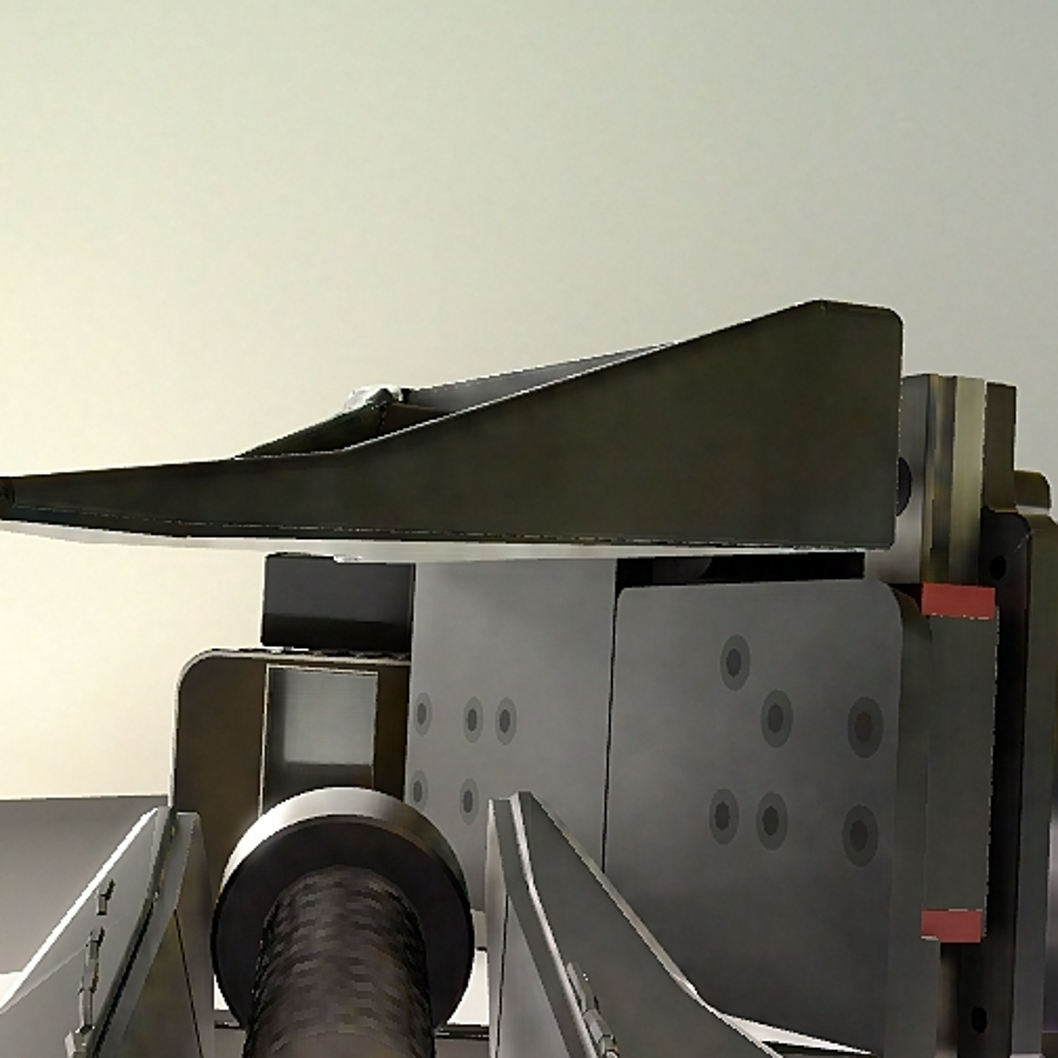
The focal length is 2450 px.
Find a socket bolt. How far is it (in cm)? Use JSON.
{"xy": [393, 930], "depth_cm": 13.5}
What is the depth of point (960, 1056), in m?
0.218
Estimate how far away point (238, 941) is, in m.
0.146
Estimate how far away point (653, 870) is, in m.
0.245
